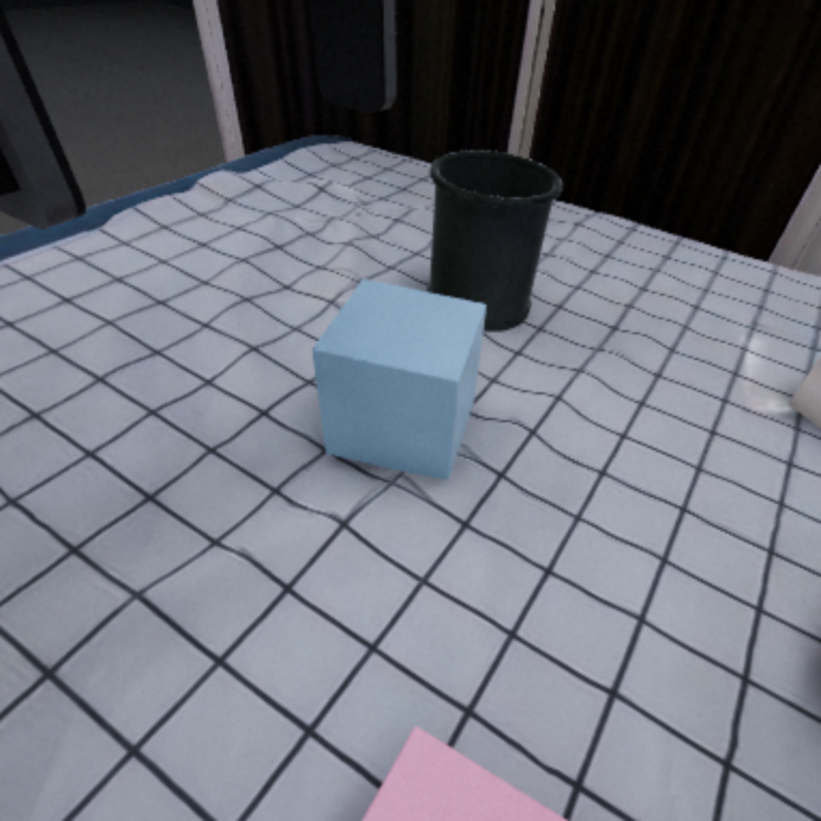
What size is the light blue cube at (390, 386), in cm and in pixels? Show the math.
Actual size ~ 9.7 cm
Edges: (374, 464), (411, 289)
Size in the image = sqrt((411 - 374)**2 + (464 - 289)**2) = 179 px
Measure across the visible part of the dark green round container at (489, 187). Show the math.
Actual size ~ 7.6 cm
Edges: (433, 225), (540, 253)
Size in the image = sqrt((540 - 433)**2 + (253 - 225)**2) = 111 px
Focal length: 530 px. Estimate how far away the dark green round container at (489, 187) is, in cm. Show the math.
Depth = focal length * actual size / size in the image = 530 * 7.6 / 111 = 36.3 cm
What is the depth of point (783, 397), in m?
0.38
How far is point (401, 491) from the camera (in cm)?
28.1
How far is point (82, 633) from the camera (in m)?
0.21
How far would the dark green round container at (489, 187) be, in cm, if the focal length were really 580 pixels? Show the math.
Depth = focal length * actual size / size in the image = 580 * 7.6 / 111 = 39.7 cm
